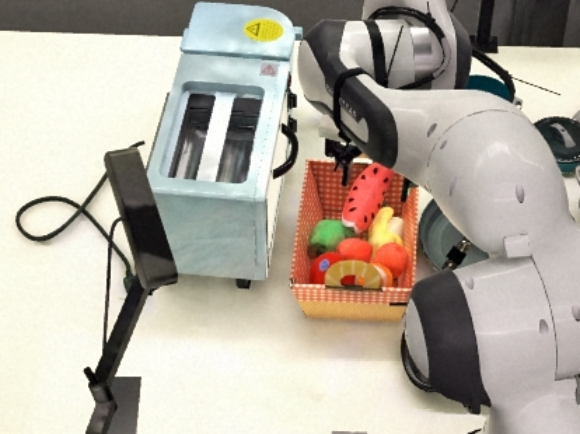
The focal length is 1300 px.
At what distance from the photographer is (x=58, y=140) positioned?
2247 millimetres

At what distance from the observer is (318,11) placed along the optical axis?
9.697 ft

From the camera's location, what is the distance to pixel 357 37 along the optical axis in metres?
1.347

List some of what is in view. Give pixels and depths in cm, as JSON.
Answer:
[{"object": "blue toaster oven", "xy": [233, 95], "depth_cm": 204.5}, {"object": "watermelon toy", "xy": [363, 192], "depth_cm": 201.5}]

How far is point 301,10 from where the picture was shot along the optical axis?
2.950 m

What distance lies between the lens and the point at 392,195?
2.080 meters

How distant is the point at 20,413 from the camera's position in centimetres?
184.4

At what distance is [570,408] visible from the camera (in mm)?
1076

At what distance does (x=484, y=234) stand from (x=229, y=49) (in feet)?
3.524

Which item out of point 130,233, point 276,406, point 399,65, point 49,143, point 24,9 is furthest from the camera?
point 24,9

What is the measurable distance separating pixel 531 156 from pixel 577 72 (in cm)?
134.5

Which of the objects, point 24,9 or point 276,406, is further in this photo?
point 24,9

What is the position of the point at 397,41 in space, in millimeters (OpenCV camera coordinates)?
(110, -181, 1337)

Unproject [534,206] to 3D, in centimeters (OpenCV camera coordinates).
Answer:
(20.0, -0.9, 106.7)

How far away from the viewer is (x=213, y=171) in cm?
192.6

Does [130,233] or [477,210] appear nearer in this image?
[477,210]

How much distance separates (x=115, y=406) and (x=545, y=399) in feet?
1.880

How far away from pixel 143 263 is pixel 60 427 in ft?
1.545
